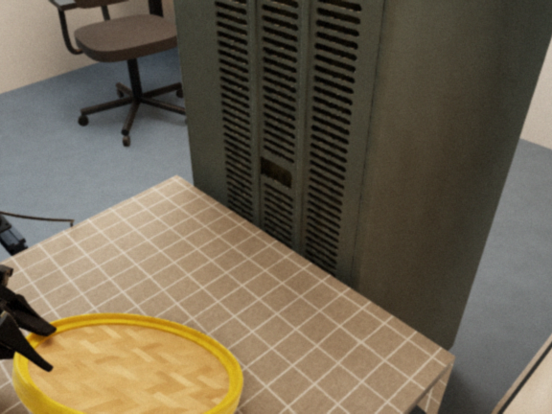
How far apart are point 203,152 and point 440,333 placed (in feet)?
2.658

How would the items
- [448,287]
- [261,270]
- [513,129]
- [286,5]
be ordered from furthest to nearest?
[448,287] > [513,129] > [261,270] > [286,5]

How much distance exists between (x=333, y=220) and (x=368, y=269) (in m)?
0.110

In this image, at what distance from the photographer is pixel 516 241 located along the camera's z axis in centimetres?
207.0

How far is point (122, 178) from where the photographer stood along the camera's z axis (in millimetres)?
2414

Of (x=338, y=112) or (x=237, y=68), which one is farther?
(x=237, y=68)

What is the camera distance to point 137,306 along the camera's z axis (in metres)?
0.800

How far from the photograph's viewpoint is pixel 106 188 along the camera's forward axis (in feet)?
7.718

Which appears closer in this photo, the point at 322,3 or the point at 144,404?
the point at 144,404

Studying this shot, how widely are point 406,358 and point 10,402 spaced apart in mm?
528

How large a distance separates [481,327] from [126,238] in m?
1.273

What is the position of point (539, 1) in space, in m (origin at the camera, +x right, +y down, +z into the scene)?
(0.438, -0.343, 0.907)

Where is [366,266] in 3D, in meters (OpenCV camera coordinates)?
(0.148, 0.098, 0.874)

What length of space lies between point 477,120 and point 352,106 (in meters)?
0.340

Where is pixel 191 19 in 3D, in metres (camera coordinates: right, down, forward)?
(-0.143, -0.315, 0.880)

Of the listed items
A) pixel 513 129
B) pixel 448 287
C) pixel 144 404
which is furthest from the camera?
pixel 448 287

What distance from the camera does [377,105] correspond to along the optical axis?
0.686 metres

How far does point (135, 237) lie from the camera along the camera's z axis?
930mm

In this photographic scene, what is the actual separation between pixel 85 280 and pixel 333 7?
559 millimetres

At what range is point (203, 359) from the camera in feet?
2.243

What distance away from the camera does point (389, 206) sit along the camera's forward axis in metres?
0.836

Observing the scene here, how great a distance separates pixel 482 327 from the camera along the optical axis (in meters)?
1.735
